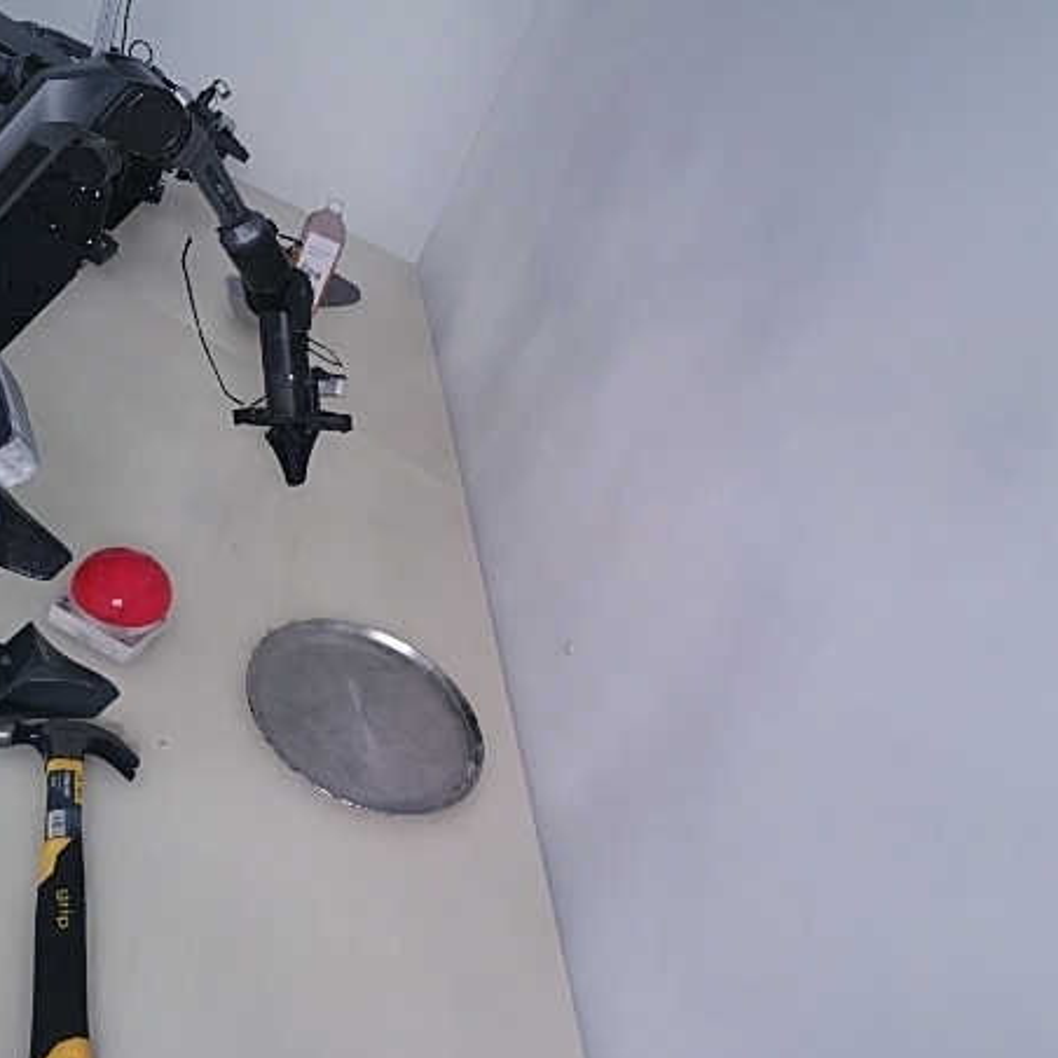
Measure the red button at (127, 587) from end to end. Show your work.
Actual size ≈ 9.6 cm
Opposite edges: (89, 645), (149, 555)
Size in pixels = √((149 - 89)² + (645 - 555)²) = 108 px
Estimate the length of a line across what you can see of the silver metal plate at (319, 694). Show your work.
Actual size ≈ 26.0 cm
Opposite edges: (257, 646), (472, 789)
Size in pixels = √((472 - 257)² + (789 - 646)²) = 258 px
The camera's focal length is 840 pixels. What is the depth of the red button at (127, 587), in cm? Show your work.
Depth = focal length × actual size / size in pixels = 840 × 9.6 / 108 = 74.7 cm
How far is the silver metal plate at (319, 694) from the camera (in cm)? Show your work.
Depth = focal length × actual size / size in pixels = 840 × 26.0 / 258 = 84.7 cm
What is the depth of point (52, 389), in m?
1.066
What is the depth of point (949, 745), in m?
0.477
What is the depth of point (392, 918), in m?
0.684
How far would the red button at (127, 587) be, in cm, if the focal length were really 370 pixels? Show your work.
Depth = focal length × actual size / size in pixels = 370 × 9.6 / 108 = 32.9 cm
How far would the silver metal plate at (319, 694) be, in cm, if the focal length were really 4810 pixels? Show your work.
Depth = focal length × actual size / size in pixels = 4810 × 26.0 / 258 = 484.7 cm
